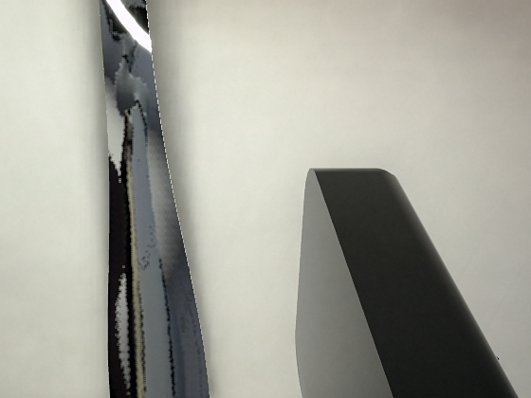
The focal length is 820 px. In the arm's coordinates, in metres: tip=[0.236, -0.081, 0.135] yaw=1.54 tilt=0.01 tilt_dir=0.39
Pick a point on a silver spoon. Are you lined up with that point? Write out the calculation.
Silver spoon: pixel (152, 253)
Going straight down, the gripper lands at: (139, 70)
Error right in the image ≈ 0.002 m
Error up in the image ≈ -0.035 m
Image right, in the arm's axes = (cos(yaw), sin(yaw)) = (cos(1.54), sin(1.54)) = (0.031, 1.000)
Image up, in the arm's axes = (-sin(yaw), cos(yaw)) = (-1.000, 0.031)
Move = error right * image right + error up * image up = 0.002 * (0.031, 1.000) + (-0.035) * (-1.000, 0.031) = (0.035, 0.001) m
Target = tip + move = (0.236, -0.081) + (0.035, 0.001) = (0.271, -0.080) m
Distance to move = sqrt(0.035^2 + 0.001^2) = 0.035 m
Lined up (within 0.02 m)? 0.035 >= 0.02, so no
